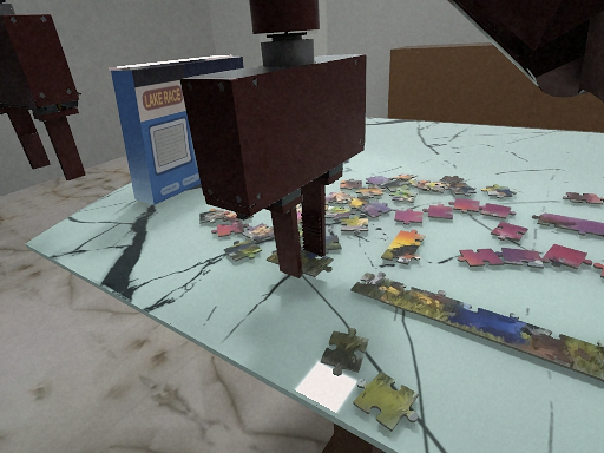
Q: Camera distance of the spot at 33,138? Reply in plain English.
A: The spot at 33,138 is at a depth of 491 mm.
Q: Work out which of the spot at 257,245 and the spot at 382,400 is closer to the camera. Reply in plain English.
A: Of the spot at 257,245 and the spot at 382,400, the lower depth value goes to the spot at 382,400.
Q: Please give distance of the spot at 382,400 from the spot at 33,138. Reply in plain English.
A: The distance from the spot at 382,400 to the spot at 33,138 is 531 mm.
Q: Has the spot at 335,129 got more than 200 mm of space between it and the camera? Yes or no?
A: yes
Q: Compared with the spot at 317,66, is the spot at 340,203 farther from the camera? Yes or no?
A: yes
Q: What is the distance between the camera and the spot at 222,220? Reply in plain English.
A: The distance between the lens and the spot at 222,220 is 476 mm.
